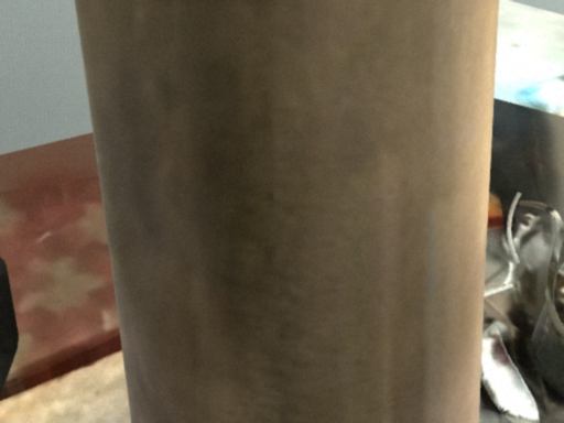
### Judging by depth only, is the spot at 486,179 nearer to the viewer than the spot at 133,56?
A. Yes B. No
B.

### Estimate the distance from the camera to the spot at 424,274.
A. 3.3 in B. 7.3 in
A.

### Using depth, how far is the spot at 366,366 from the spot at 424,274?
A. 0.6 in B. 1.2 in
A.

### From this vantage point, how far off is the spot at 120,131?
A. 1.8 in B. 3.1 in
B.

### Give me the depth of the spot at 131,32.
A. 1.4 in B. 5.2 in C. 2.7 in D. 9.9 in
C.

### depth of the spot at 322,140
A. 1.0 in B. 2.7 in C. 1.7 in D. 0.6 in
B.

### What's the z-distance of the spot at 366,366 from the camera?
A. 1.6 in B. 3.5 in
B.

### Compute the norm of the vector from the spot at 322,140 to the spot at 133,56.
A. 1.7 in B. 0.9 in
B.

